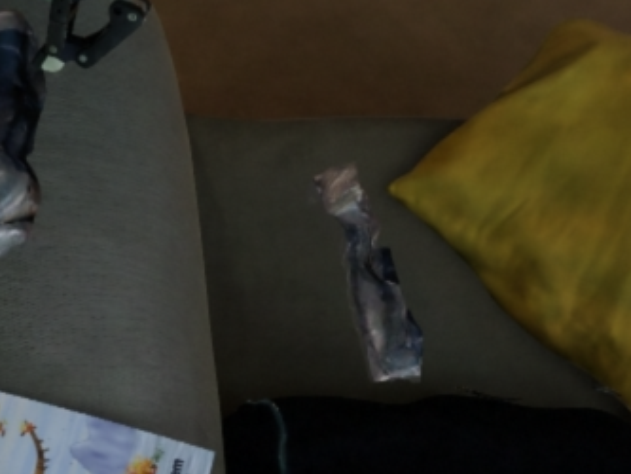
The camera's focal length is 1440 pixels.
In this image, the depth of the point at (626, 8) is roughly 2.4 m.
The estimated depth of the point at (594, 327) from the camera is 1.4 m.
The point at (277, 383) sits 1.3 m from the camera.
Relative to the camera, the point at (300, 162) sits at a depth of 1.4 m.
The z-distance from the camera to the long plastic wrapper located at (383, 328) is 1.3 m.
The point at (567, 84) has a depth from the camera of 1.5 m.
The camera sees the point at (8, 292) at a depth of 1.0 m.
